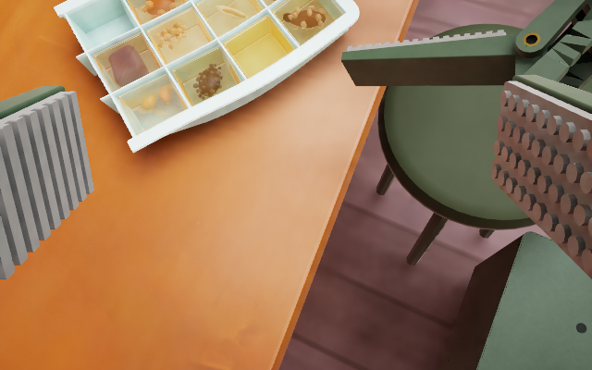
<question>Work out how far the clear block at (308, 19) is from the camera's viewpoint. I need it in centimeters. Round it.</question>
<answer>29 centimeters</answer>
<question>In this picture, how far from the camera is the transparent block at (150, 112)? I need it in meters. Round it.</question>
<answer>0.28 meters</answer>
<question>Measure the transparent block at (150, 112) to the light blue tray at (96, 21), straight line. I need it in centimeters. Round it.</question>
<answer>8 centimeters</answer>
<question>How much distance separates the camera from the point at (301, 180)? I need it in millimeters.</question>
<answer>277 millimeters</answer>
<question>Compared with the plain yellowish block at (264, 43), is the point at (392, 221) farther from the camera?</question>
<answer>Yes</answer>
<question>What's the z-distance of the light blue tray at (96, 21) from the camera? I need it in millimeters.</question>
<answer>311 millimeters</answer>
